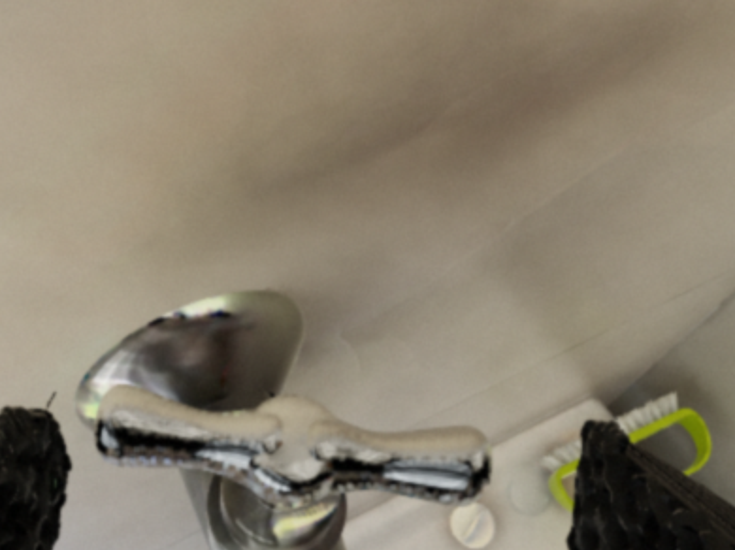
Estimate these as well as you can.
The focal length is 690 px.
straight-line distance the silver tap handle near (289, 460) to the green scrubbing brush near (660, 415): 16.1 in
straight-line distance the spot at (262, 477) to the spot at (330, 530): 1.3 in
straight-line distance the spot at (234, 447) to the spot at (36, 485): 1.1 in
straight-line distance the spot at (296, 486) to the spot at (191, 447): 0.6 in
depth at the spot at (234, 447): 3.7 in
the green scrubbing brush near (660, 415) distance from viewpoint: 17.8 in
